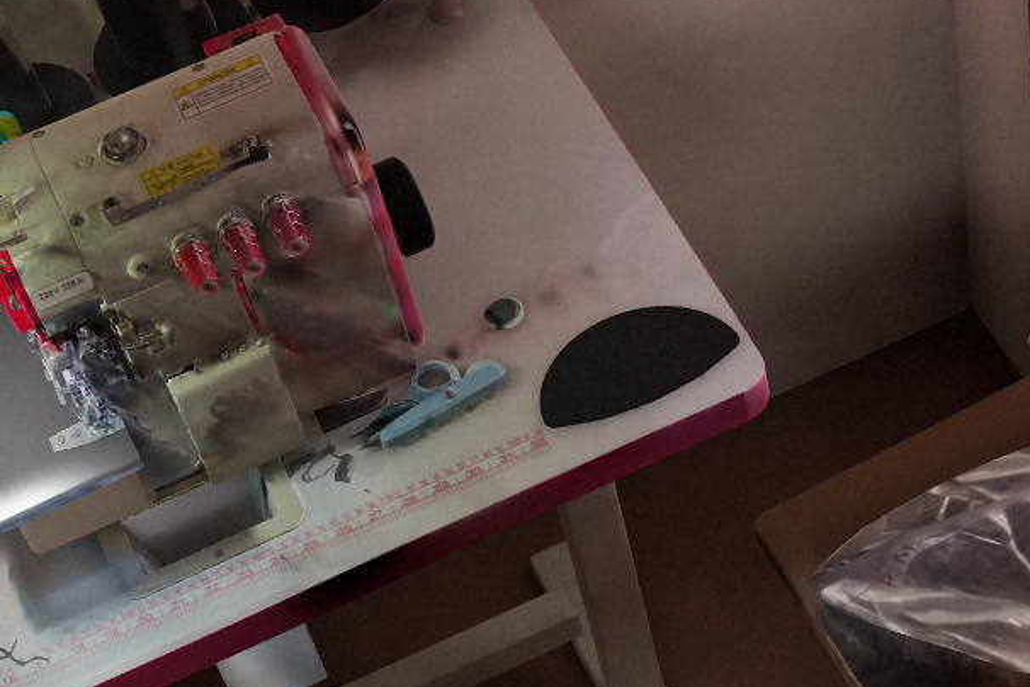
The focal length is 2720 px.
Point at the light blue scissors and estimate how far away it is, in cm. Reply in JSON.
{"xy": [420, 402], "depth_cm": 199.6}
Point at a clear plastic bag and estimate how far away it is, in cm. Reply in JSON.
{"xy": [959, 580], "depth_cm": 212.2}
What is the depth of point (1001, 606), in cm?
211.8
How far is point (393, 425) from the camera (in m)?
1.982
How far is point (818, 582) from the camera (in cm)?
215.5
